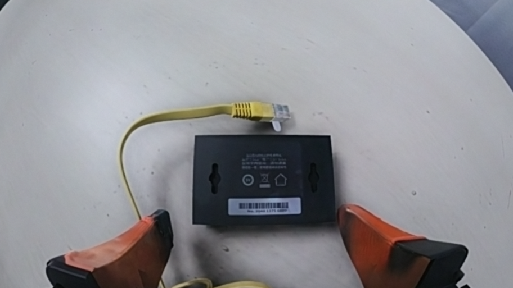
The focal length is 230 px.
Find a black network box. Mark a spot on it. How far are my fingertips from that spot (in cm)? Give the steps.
Where the fingertips would meet: pixel (258, 222), depth ≈ 12.2 cm
Black network box: pixel (305, 179), depth ≈ 12.9 cm
Forward = object depth - fingertip depth = 12.9 - 12.2 = 0.7 cm
Right of the fingertips ≈ 2.7 cm
Down from the fingertips ≈ -2.3 cm
Total distance = √(forward² + right² + down²) = √(0.7² + 2.7² + (-2.3)²) = 3.6 cm
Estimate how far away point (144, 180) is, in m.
0.148
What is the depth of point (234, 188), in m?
0.127
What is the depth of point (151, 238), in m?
0.094
